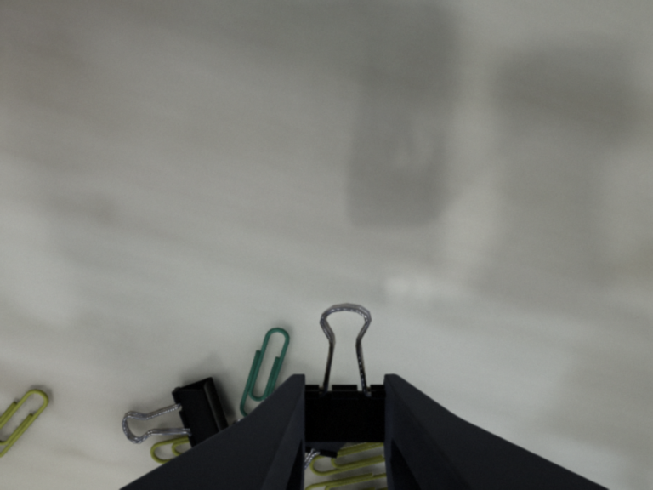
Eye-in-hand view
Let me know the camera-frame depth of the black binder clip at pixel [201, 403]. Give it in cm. 15.0
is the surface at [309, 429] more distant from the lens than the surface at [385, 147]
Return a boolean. False
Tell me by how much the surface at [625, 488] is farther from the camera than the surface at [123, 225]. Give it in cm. 3.0
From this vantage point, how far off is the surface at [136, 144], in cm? 13.4
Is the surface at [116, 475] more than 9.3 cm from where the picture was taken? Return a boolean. True
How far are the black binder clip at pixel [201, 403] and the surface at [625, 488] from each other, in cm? 14.2
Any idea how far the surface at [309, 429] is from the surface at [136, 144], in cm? 8.4
